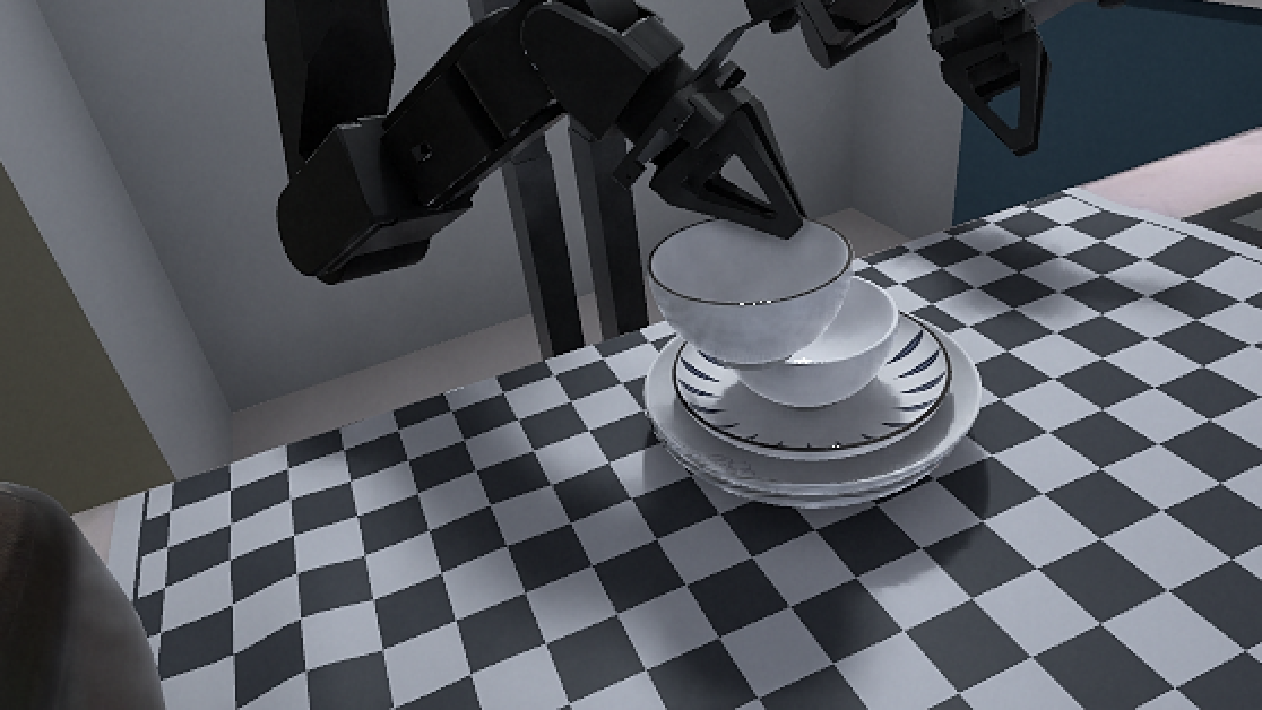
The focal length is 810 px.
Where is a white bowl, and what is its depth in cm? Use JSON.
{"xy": [799, 286], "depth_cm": 48.5}
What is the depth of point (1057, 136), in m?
1.67
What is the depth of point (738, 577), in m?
0.48
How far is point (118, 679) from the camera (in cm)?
31.6
